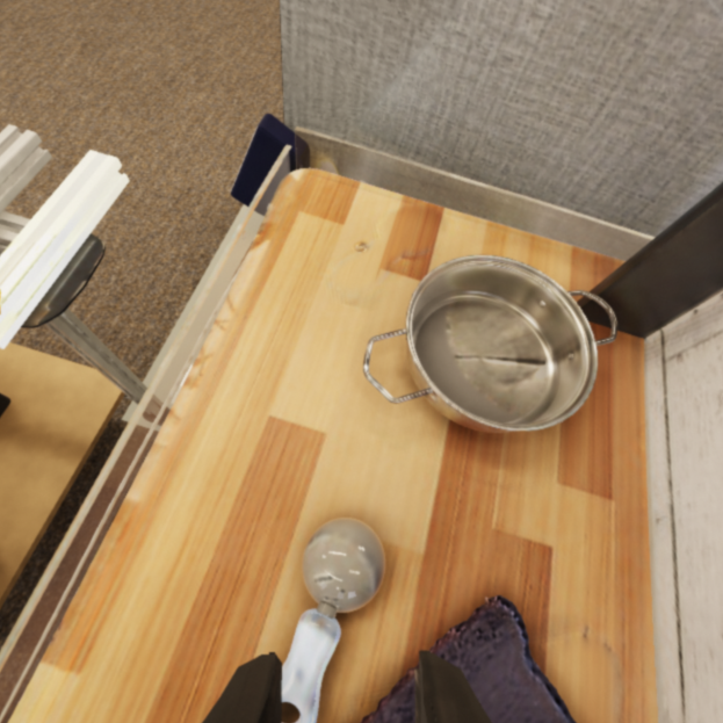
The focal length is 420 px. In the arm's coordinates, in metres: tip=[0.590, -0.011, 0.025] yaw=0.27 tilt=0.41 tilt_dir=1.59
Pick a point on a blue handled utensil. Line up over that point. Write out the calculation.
Blue handled utensil: pixel (338, 557)
Spot straight below the gripper: (338, 656)
Offset right in the picture ≈ -0.002 m
Offset up in the picture ≈ 0.037 m
Picture right, in the arm's axes = (cos(yaw), sin(yaw)) = (cos(0.27), sin(0.27)) = (0.964, 0.267)
Picture up, in the arm's axes = (-sin(yaw), cos(yaw)) = (-0.267, 0.964)
Move = offset right * picture right + offset up * picture up = -0.002 * (0.964, 0.267) + 0.037 * (-0.267, 0.964) = (-0.012, 0.035) m
Target = tip + move = (0.590, -0.011) + (-0.012, 0.035) = (0.578, 0.024) m
Length of the move = sqrt((-0.012)^2 + 0.035^2) = 0.037 m
Lined up before moving (within 0.02 m)? 0.037 >= 0.02, so no
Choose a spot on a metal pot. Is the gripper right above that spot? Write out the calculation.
Metal pot: pixel (525, 342)
Spot straight below the gripper: (338, 656)
Offset right in the picture ≈ 0.105 m
Offset up in the picture ≈ 0.148 m
Picture right, in the arm's axes = (cos(yaw), sin(yaw)) = (cos(0.27), sin(0.27)) = (0.964, 0.267)
Picture up, in the arm's axes = (-sin(yaw), cos(yaw)) = (-0.267, 0.964)
Move = offset right * picture right + offset up * picture up = 0.105 * (0.964, 0.267) + 0.148 * (-0.267, 0.964) = (0.062, 0.171) m
Target = tip + move = (0.590, -0.011) + (0.062, 0.171) = (0.652, 0.160) m
Length of the move = sqrt(0.062^2 + 0.171^2) = 0.182 m
Lined up (within 0.02 m)? 0.182 >= 0.02, so no
